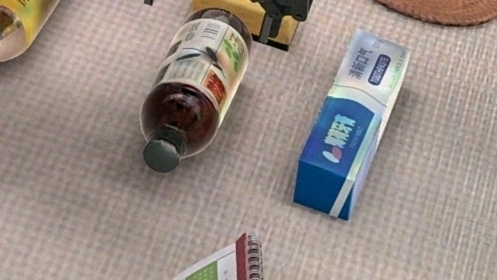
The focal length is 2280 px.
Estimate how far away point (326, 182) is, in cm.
175.4
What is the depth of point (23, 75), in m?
1.836
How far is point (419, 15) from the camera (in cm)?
204.4
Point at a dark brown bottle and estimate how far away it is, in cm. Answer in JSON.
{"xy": [200, 92], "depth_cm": 175.9}
